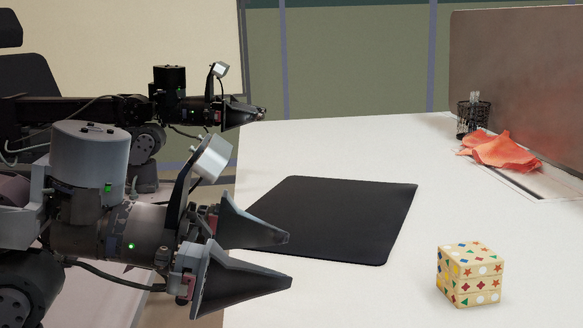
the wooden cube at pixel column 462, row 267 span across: 7.8 centimeters
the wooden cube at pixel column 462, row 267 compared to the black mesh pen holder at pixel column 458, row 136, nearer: the wooden cube
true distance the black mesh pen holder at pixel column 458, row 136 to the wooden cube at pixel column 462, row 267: 89.8 centimeters
